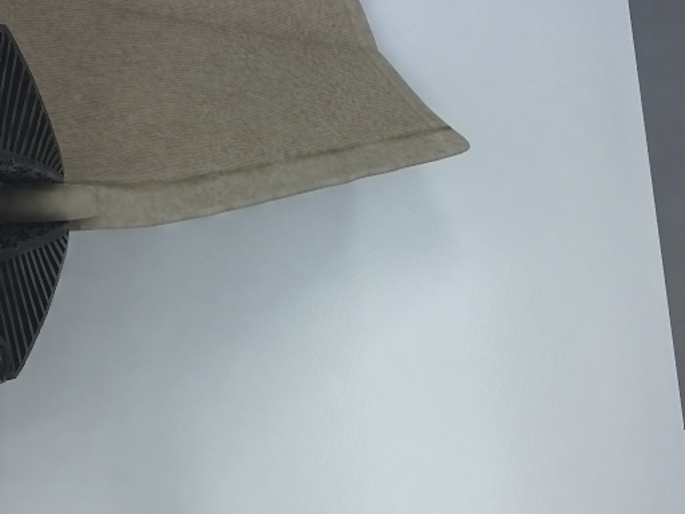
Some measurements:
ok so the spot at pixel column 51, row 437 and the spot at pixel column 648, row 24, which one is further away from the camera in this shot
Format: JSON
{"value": "spot at pixel column 648, row 24"}
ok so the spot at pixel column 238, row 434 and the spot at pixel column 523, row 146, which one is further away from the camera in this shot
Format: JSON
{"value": "spot at pixel column 523, row 146"}
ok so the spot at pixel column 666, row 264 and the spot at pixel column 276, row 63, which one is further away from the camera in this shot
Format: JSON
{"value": "spot at pixel column 666, row 264"}
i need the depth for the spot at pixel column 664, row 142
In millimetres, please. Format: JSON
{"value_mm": 1759}
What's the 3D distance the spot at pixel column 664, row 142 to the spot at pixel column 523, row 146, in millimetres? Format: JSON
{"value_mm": 1491}
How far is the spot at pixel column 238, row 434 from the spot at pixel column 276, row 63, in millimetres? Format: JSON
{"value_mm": 160}
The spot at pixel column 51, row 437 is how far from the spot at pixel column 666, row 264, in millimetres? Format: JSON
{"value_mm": 1672}
